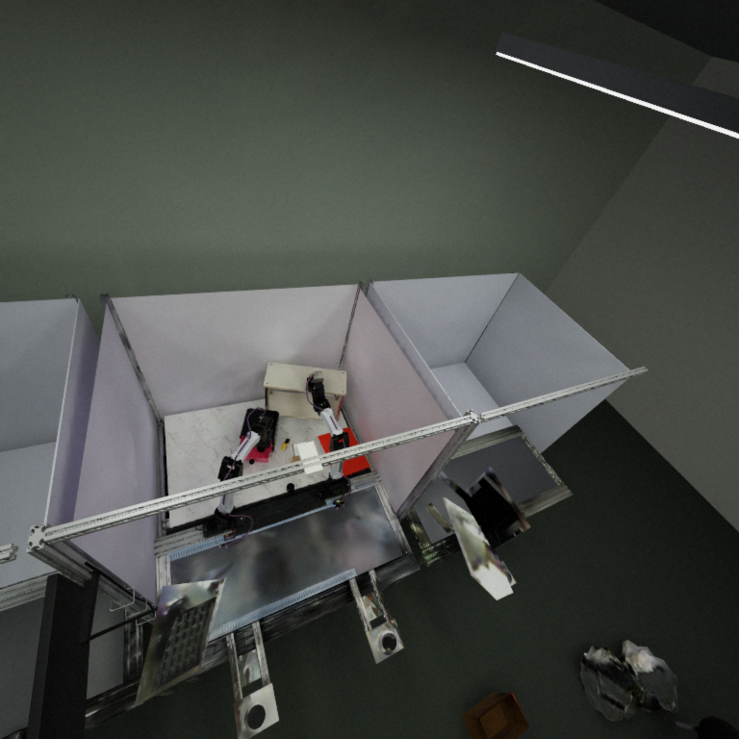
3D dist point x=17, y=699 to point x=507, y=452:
8.9 feet
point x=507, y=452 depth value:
8.3 feet
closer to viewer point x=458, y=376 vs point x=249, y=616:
point x=249, y=616
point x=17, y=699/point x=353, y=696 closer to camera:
point x=17, y=699
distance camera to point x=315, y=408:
6.1 feet
